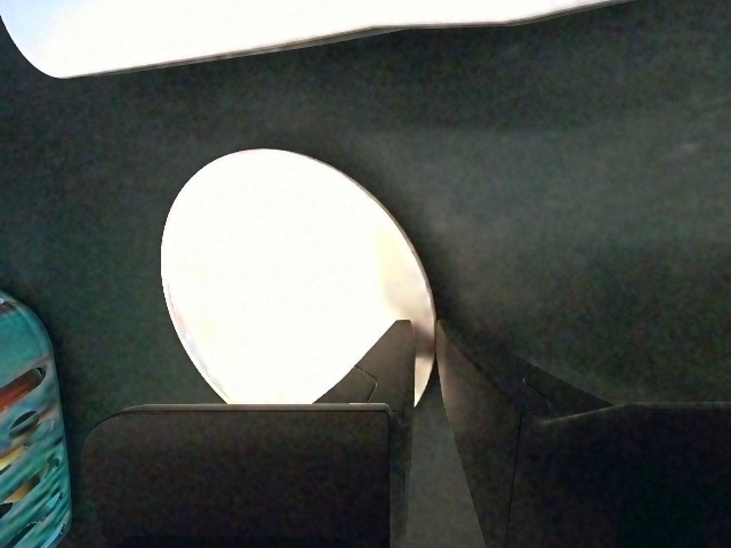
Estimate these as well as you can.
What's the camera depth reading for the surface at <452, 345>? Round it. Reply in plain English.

Depth: 9 centimetres.

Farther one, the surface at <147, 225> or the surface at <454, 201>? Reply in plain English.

The surface at <147, 225> is farther.

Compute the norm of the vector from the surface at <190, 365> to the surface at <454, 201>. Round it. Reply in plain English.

About 13 centimetres apart.

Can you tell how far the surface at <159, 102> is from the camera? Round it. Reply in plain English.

13 centimetres, roughly.

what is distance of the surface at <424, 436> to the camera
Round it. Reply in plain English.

That's 13 centimetres.

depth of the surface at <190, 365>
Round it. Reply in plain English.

Roughly 17 centimetres from the viewpoint.

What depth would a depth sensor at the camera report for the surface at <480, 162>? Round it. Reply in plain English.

Close to 10 centimetres.

